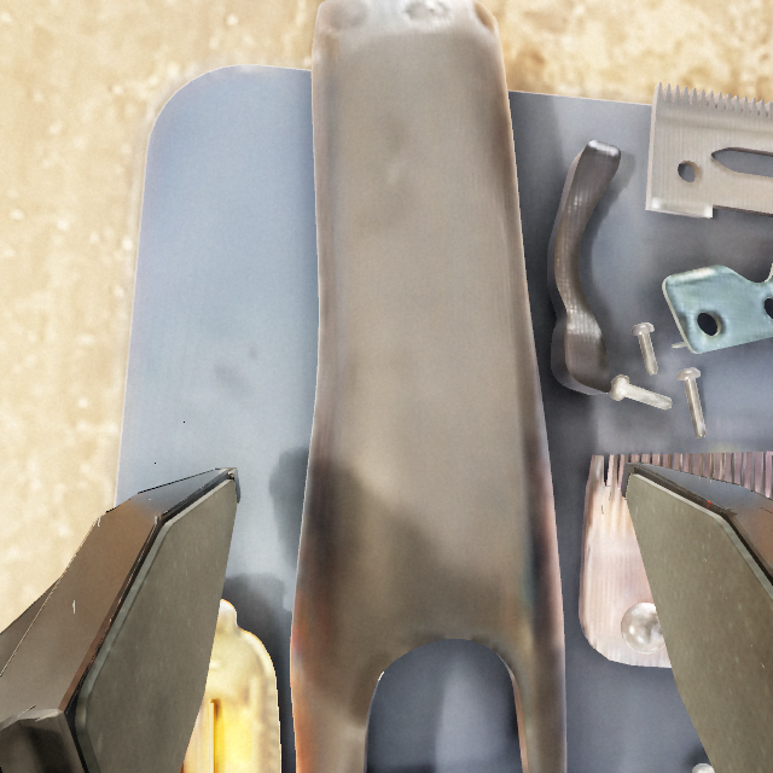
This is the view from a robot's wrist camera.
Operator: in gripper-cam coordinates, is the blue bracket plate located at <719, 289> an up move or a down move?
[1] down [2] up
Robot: 2
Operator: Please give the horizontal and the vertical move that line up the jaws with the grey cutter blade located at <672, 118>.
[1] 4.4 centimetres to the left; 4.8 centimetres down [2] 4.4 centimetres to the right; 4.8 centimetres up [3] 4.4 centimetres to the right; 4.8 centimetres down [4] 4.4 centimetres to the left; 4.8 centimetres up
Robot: 2
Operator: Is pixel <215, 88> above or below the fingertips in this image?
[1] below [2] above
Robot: 2
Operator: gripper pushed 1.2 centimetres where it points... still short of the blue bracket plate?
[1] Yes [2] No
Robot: 1
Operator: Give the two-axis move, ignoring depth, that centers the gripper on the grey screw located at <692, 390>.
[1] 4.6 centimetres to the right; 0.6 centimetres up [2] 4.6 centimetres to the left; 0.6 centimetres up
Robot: 1
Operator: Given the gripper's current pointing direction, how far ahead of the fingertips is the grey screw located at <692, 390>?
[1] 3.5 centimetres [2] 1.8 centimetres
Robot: 2
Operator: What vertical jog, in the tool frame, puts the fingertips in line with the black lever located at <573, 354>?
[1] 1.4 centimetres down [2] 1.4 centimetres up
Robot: 2
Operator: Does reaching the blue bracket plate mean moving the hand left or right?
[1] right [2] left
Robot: 1
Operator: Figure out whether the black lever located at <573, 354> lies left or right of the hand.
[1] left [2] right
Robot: 2
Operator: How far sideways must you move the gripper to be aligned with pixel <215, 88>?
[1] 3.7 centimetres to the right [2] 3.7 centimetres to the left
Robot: 2
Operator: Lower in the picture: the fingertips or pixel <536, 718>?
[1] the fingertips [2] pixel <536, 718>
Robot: 2
